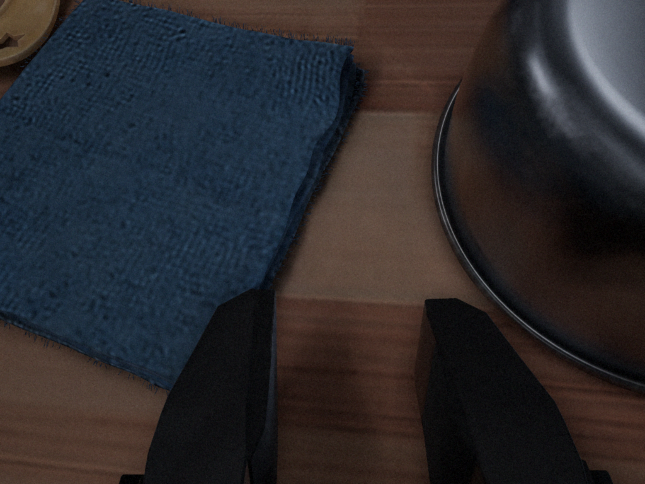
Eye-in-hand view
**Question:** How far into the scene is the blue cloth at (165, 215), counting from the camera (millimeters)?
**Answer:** approximately 148 millimeters

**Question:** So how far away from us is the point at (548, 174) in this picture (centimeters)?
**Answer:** approximately 10.5 centimeters

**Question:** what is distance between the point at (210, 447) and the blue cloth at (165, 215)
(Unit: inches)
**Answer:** approximately 3.2 inches

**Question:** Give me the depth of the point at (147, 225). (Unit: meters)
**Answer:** approximately 0.147 meters

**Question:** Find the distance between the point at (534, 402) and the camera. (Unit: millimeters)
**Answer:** approximately 88 millimeters

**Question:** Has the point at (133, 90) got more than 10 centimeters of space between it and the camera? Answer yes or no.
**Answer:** yes

